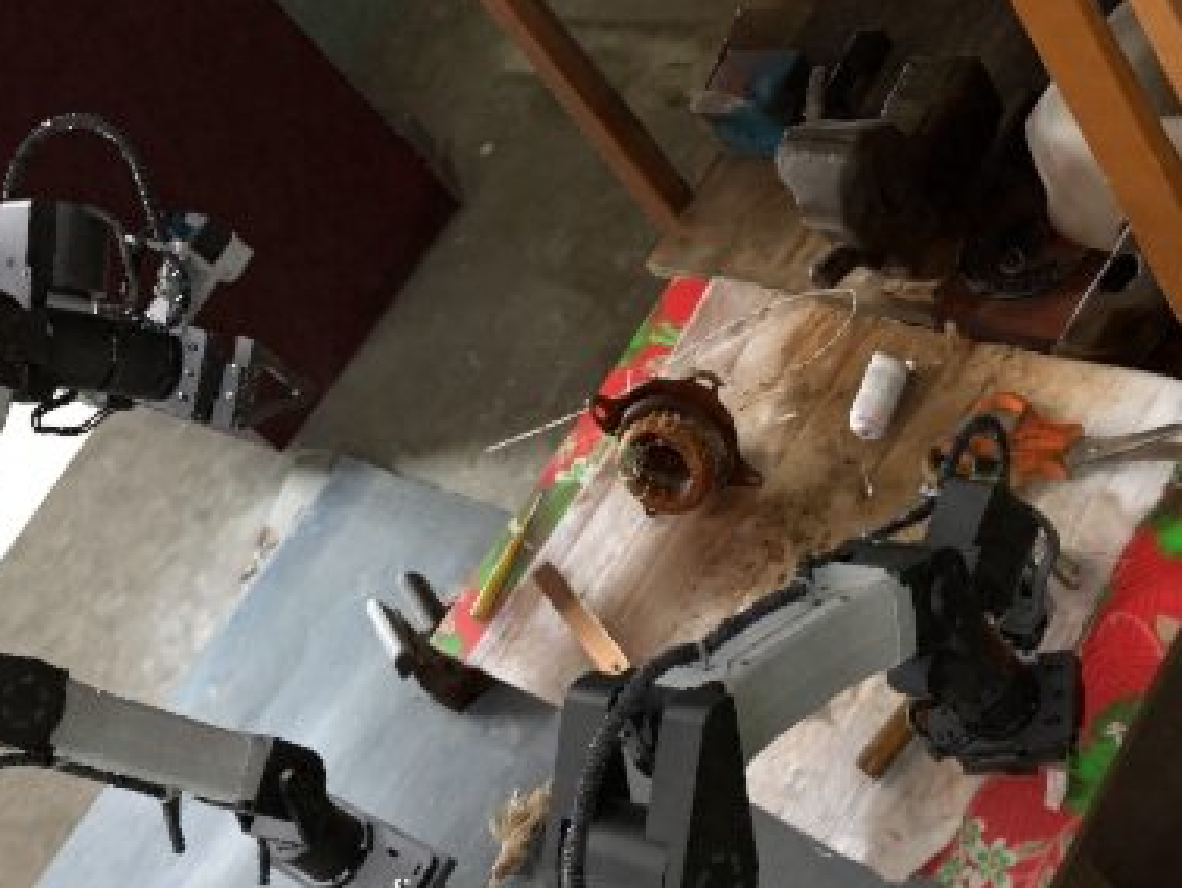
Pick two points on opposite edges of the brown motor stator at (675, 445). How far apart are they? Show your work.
Actual size ≈ 11.1 cm
Opposite edges: (650, 379), (698, 504)
Apparent size = √((698 − 650)² + (504 − 379)²) = 134 px
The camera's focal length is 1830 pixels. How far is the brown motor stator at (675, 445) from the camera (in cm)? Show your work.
Depth = focal length × actual size / apparent size = 1830 × 11.1 / 134 = 151.6 cm
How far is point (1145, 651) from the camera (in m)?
1.293
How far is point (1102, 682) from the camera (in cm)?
129.7
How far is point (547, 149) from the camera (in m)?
2.536
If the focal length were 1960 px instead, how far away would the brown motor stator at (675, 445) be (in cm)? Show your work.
Depth = focal length × actual size / apparent size = 1960 × 11.1 / 134 = 162.4 cm
